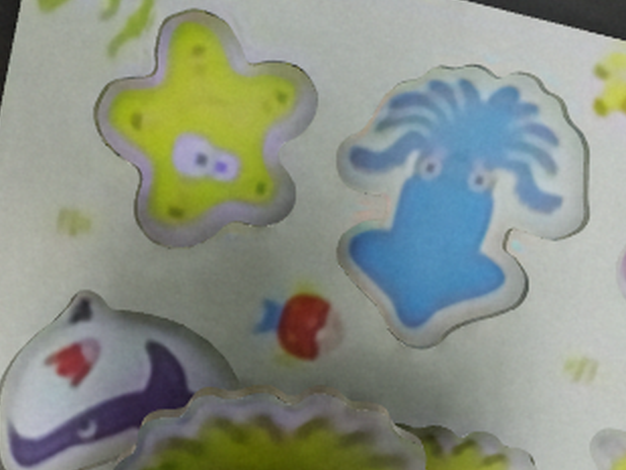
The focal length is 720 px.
Quick one: depth of point [456, 165] in inches? About 7 inches.
How far off is point [456, 165] from point [57, 398] in inches? About 4 inches.
Calculate the distance from point [31, 333] to point [130, 375]. (in inches) About 1 inch.
Estimate the distance from the camera to point [55, 238]. (in inches) About 6 inches.
How far away does point [402, 323] sit from the point where this was shot in inches? About 7 inches.
